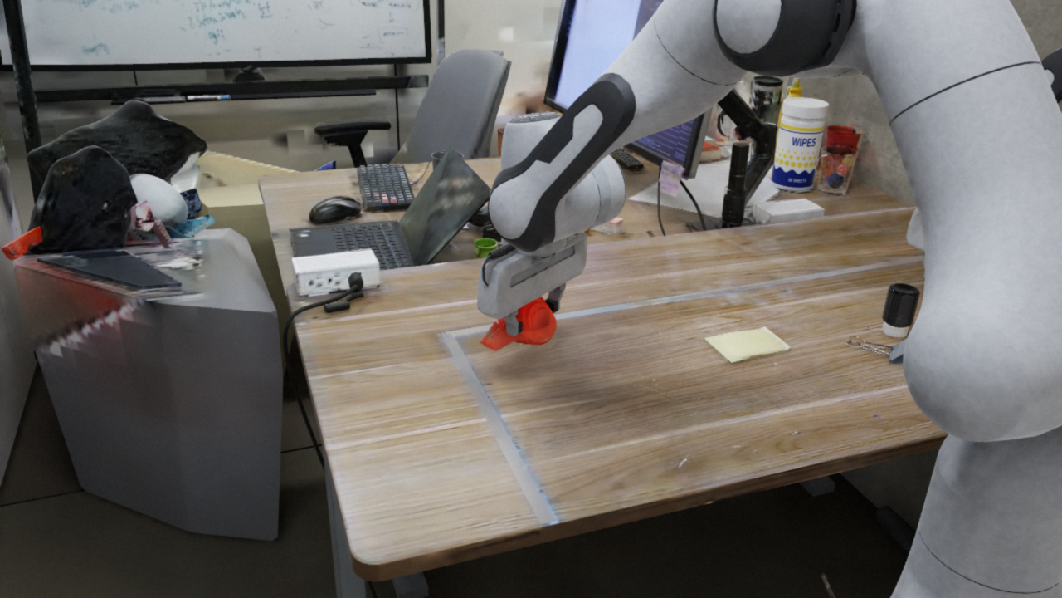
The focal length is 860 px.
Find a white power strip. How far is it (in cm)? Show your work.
Location: (314, 267)
Edges: (293, 277), (379, 267)
Apparent size = √((379 − 293)² + (277 − 267)²) = 87 px
Real size ≈ 14.2 cm
Depth = focal length × real size ÷ apparent size = 860 × 14.2 ÷ 87 = 140.4 cm
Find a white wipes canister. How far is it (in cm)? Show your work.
Location: (791, 154)
Edges: (791, 190), (806, 98)
Apparent size = √((806 − 791)² + (190 − 98)²) = 93 px
Real size ≈ 23.0 cm
Depth = focal length × real size ÷ apparent size = 860 × 23.0 ÷ 93 = 212.7 cm
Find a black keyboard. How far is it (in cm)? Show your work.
Location: (377, 179)
Edges: (360, 188), (410, 185)
Apparent size = √((410 − 360)² + (188 − 185)²) = 50 px
Real size ≈ 12.1 cm
Depth = focal length × real size ÷ apparent size = 860 × 12.1 ÷ 50 = 208.1 cm
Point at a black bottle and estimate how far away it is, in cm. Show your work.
Location: (895, 305)
Edges: (895, 327), (905, 284)
Apparent size = √((905 − 895)² + (327 − 284)²) = 44 px
Real size ≈ 7.1 cm
Depth = focal length × real size ÷ apparent size = 860 × 7.1 ÷ 44 = 138.8 cm
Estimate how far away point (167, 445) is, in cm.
205.1
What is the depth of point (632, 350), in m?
1.313
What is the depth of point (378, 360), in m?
1.268
